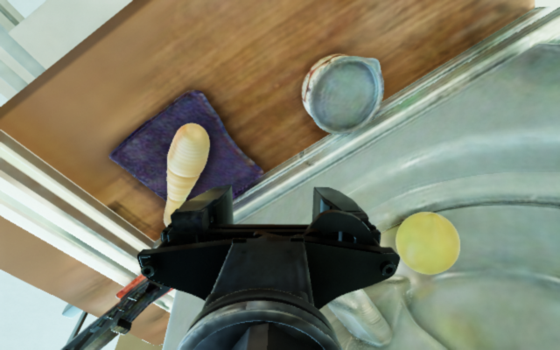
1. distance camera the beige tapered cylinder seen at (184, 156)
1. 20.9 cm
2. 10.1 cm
1.
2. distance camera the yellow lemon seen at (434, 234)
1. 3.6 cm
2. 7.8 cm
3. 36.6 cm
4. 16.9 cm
4.
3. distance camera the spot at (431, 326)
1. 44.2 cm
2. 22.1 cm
2.
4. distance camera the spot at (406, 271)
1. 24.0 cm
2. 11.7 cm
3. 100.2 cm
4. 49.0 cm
1.
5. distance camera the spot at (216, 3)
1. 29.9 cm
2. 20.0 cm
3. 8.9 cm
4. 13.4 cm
2.
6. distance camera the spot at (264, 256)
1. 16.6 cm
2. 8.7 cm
2.
